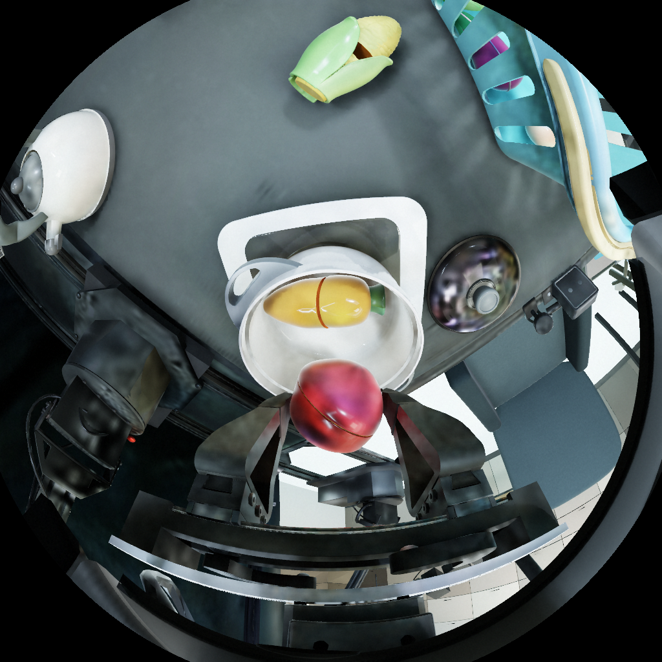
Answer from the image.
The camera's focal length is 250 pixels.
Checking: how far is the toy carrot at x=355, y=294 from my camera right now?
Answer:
roughly 15.3 cm
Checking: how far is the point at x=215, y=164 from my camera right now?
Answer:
roughly 15.3 cm
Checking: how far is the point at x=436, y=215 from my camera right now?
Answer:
roughly 18.2 cm
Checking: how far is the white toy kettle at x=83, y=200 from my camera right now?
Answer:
roughly 12.1 cm
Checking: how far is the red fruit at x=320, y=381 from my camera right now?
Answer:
roughly 12.0 cm
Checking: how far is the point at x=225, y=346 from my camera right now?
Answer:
roughly 27.2 cm
